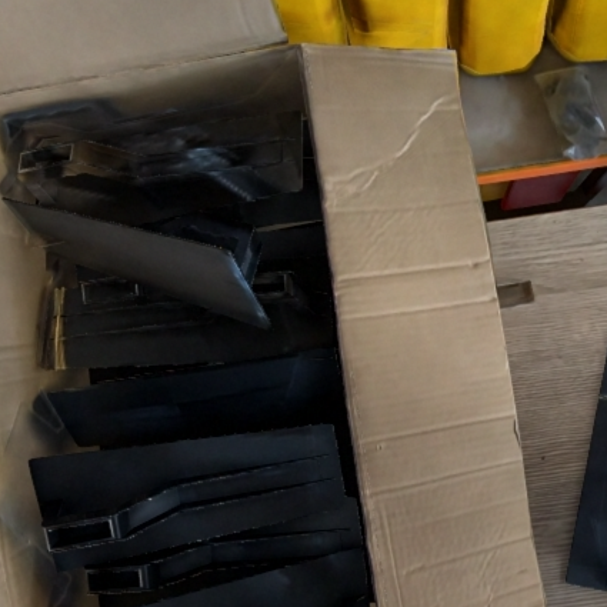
Estimate the true distance between the black ribbed panel at 606,527 and the small plastic bag at 593,139. (in cm) Answer: 45.7 cm
Compute the depth of the small plastic bag at 593,139 in camera coordinates. (in cm) Answer: 73.3 cm
From this vantage point, how far off is point 380,364, in cm? Answer: 59.1 cm
Could you work out the distance between point 76,422 and point 134,342, in cm? Answer: 11.4 cm
Could you tell me how far apart point 216,319 and point 400,62 really are, in cm? Answer: 32.3 cm
